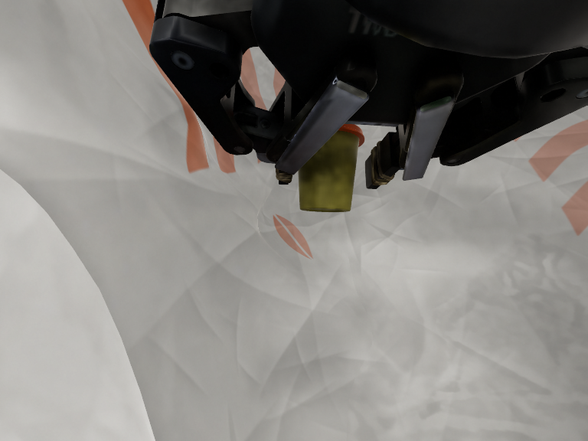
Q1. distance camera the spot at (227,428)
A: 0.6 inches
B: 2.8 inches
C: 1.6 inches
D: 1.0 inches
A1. B

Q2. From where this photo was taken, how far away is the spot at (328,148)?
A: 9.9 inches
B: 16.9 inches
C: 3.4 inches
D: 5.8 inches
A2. D

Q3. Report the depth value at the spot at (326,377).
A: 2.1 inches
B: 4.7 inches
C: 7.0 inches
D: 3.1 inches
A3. B

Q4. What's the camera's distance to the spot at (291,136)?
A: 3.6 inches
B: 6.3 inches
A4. A

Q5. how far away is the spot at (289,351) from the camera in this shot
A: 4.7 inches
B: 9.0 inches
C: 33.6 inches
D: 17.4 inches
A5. A

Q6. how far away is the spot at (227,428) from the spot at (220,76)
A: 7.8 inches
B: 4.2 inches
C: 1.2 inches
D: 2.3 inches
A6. B

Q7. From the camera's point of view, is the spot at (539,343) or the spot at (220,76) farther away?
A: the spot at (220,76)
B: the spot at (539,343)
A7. B

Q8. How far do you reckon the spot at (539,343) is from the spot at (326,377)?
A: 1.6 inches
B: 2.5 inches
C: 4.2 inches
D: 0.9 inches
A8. C

